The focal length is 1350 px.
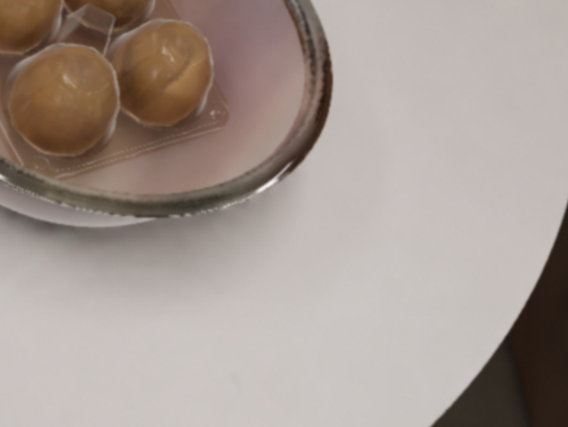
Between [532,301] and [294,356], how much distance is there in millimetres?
1061

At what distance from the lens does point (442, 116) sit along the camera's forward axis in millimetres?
683

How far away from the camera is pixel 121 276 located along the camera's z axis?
0.552 meters

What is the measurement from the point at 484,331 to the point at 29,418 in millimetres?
216

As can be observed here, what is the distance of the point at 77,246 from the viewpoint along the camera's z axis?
1.813 feet

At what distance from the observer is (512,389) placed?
1590 mm

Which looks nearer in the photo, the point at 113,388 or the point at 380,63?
the point at 113,388

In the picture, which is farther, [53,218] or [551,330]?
[551,330]

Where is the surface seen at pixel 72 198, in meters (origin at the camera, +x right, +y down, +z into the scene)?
(-0.074, -0.005, 0.470)

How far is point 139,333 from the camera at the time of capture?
0.540m

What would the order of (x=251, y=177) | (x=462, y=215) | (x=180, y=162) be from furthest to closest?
(x=462, y=215)
(x=180, y=162)
(x=251, y=177)

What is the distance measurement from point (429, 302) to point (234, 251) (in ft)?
0.308

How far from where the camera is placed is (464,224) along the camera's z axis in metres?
0.645

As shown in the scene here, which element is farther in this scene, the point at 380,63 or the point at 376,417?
the point at 380,63

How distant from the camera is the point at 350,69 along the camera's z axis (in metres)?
0.677

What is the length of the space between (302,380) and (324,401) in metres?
0.012

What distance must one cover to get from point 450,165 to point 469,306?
8.2 centimetres

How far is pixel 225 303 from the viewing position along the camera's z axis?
56.4cm

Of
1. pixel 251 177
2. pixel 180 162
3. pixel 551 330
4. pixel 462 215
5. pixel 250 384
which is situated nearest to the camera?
pixel 251 177

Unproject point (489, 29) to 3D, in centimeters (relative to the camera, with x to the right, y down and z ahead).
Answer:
(11.3, -10.1, 73.9)

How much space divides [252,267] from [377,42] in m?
0.172

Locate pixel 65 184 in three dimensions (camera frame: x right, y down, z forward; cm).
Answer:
(-7.6, -1.0, 47.2)

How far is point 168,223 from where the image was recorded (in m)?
0.577
